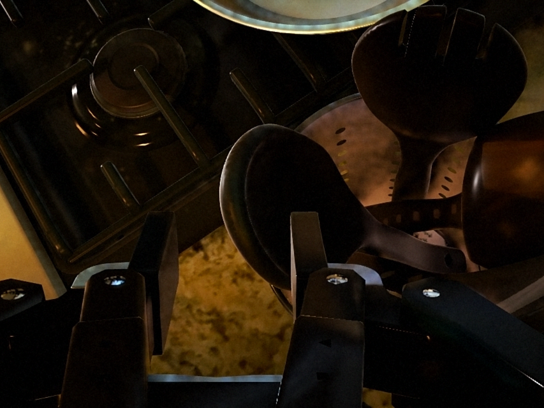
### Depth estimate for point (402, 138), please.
30.4 cm

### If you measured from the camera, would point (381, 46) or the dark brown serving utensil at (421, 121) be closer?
Point (381, 46)

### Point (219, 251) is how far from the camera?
46.4 cm

